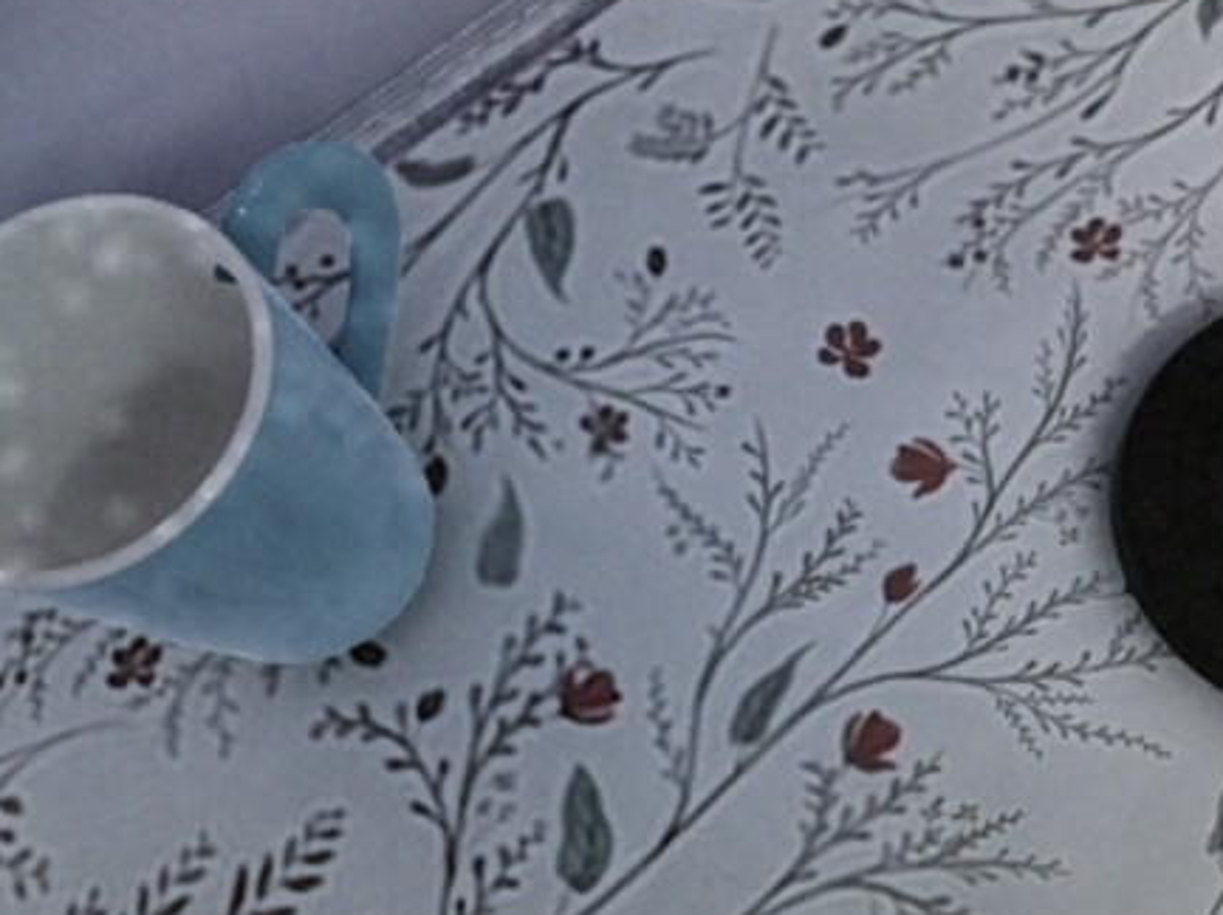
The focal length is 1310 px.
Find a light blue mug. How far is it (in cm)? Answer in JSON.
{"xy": [83, 365], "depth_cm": 30.3}
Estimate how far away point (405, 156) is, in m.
0.396
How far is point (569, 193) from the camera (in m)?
0.386
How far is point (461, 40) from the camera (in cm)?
41.8
